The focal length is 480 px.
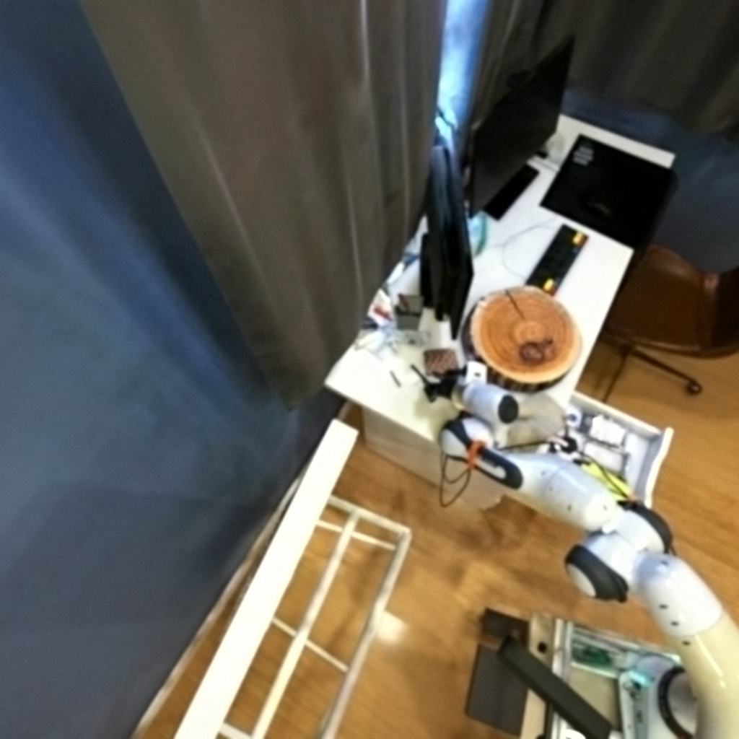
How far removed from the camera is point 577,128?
1947 millimetres

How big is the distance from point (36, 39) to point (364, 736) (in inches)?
81.53

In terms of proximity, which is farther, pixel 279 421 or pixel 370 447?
pixel 370 447

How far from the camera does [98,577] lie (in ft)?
3.361

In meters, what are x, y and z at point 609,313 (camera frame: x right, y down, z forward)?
(0.942, -0.220, 1.866)

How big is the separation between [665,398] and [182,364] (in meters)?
2.170

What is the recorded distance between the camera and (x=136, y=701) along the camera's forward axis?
1.565m

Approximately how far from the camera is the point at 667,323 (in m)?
1.835

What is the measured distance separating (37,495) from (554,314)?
1385mm

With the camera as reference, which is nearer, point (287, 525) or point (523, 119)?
point (287, 525)

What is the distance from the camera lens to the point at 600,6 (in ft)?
5.306

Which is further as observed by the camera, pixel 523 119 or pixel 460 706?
pixel 460 706

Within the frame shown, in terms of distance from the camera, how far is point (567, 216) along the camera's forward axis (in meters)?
1.745

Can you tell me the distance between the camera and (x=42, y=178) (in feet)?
1.773

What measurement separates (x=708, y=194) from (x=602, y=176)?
59.5 centimetres

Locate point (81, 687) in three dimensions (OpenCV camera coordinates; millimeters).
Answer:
(-718, 794, 1187)

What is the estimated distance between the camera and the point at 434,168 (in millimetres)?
1344
